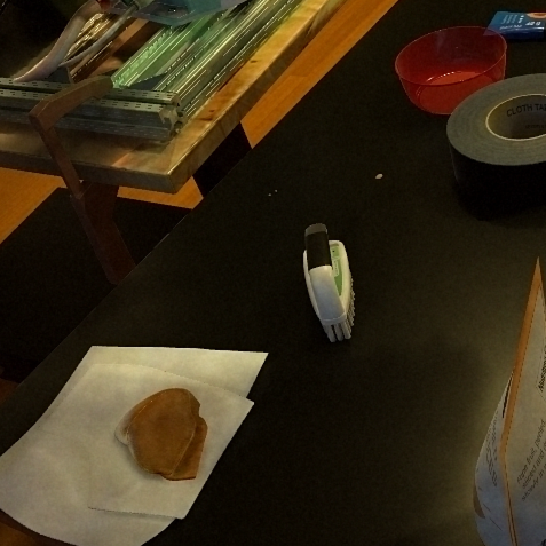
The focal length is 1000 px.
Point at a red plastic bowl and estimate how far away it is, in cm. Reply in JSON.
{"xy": [426, 70], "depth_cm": 112.2}
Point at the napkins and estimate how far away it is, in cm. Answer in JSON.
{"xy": [78, 445], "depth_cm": 81.5}
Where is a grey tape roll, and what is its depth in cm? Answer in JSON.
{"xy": [507, 124], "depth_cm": 98.4}
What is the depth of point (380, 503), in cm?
70.9
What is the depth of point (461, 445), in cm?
73.0
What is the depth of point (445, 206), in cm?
94.9
